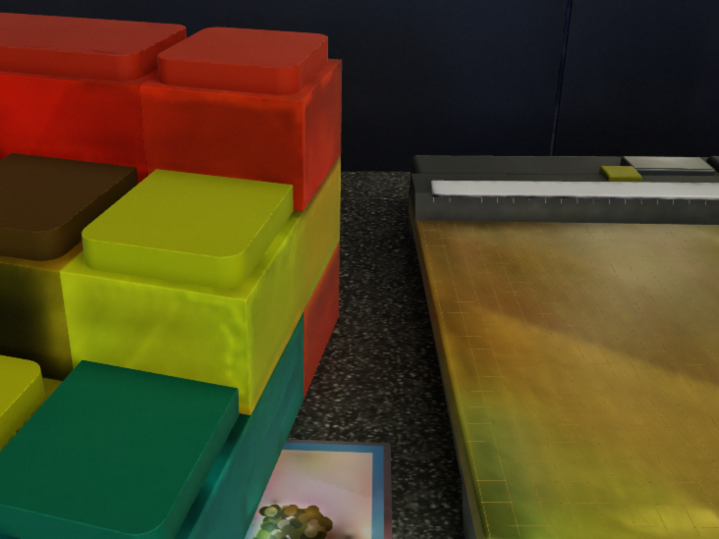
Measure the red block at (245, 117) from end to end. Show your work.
Real size ≈ 12.8 cm
Endpoints: (141, 110), (340, 124)
Size in pixels = √((340 - 141)² + (124 - 110)²) = 199 px
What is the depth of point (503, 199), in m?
0.610
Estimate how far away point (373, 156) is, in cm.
82.9
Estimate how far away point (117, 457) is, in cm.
32.8
